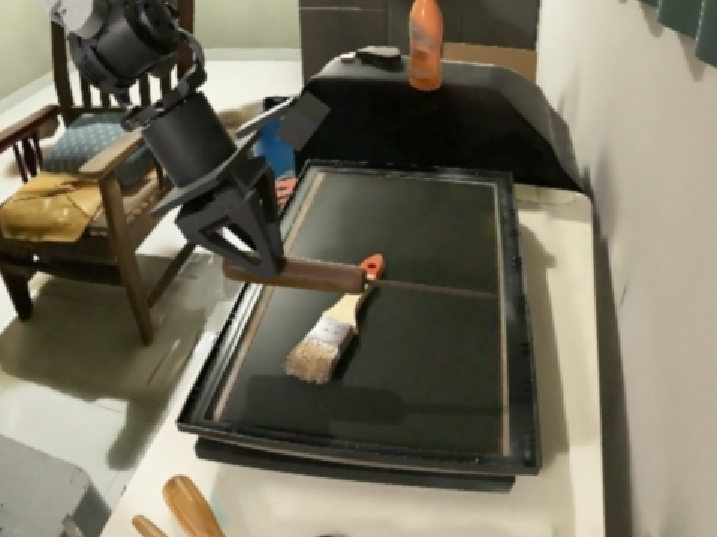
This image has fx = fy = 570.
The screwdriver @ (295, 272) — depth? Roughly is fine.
45 cm, roughly.
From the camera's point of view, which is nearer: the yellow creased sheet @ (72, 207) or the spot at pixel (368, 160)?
The closer one is the spot at pixel (368, 160).
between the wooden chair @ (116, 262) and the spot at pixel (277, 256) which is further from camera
That's the wooden chair @ (116, 262).
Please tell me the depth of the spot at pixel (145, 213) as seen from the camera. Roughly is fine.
149 cm from the camera.
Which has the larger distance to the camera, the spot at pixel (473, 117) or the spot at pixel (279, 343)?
The spot at pixel (473, 117) is farther.
